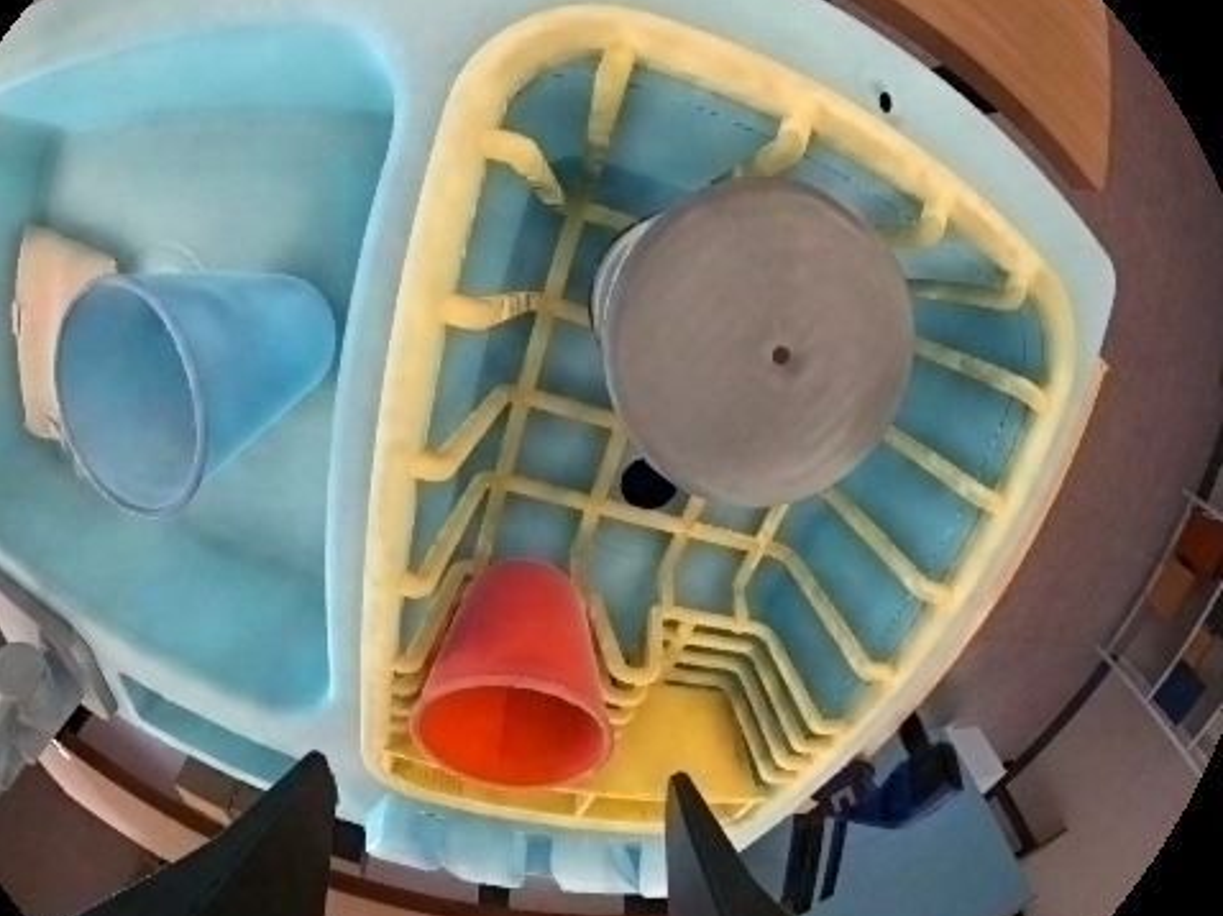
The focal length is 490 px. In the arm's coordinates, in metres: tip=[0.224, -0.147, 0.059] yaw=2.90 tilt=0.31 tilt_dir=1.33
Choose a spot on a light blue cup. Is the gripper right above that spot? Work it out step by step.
Light blue cup: at (131, 405)
Going straight down, the gripper lands at: (518, 591)
Error right in the picture ≈ -0.091 m
Error up in the picture ≈ 0.062 m
Picture right, in the arm's axes = (cos(yaw), sin(yaw)) = (cos(2.90), sin(2.90)) = (-0.971, 0.239)
Picture up, in the arm's axes = (-sin(yaw), cos(yaw)) = (-0.239, -0.971)
Move = error right * picture right + error up * picture up = -0.091 * (-0.971, 0.239) + 0.062 * (-0.239, -0.971) = (0.074, -0.082) m
New position = tip + move = (0.224, -0.147) + (0.074, -0.082) = (0.298, -0.229) m
Length of the move = sqrt(0.074^2 + (-0.082)^2) = 0.110 m
Lined up (within 0.02 m)? 0.110 >= 0.02, so no
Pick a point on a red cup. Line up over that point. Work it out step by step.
Red cup: at (541, 715)
Going straight down, the gripper lands at: (518, 591)
Error right in the picture ≈ 0.007 m
Error up in the picture ≈ -0.023 m
Picture right, in the arm's axes = (cos(yaw), sin(yaw)) = (cos(2.90), sin(2.90)) = (-0.971, 0.239)
Picture up, in the arm's axes = (-sin(yaw), cos(yaw)) = (-0.239, -0.971)
Move = error right * picture right + error up * picture up = 0.007 * (-0.971, 0.239) + (-0.023) * (-0.239, -0.971) = (-0.001, 0.024) m
New position = tip + move = (0.224, -0.147) + (-0.001, 0.024) = (0.223, -0.123) m
Length of the move = sqrt((-0.001)^2 + 0.024^2) = 0.024 m
Lined up to begin with (within 0.02 m)? 0.024 >= 0.02, so no
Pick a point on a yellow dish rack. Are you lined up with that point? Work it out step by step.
Yellow dish rack: at (638, 761)
Going straight down, the gripper lands at: (518, 591)
Error right in the picture ≈ 0.035 m
Error up in the picture ≈ -0.045 m
Picture right, in the arm's axes = (cos(yaw), sin(yaw)) = (cos(2.90), sin(2.90)) = (-0.971, 0.239)
Picture up, in the arm's axes = (-sin(yaw), cos(yaw)) = (-0.239, -0.971)
Move = error right * picture right + error up * picture up = 0.035 * (-0.971, 0.239) + (-0.045) * (-0.239, -0.971) = (-0.023, 0.052) m
New position = tip + move = (0.224, -0.147) + (-0.023, 0.052) = (0.201, -0.095) m
Length of the move = sqrt((-0.023)^2 + 0.052^2) = 0.057 m
Lined up (within 0.02 m)? 0.057 >= 0.02, so no
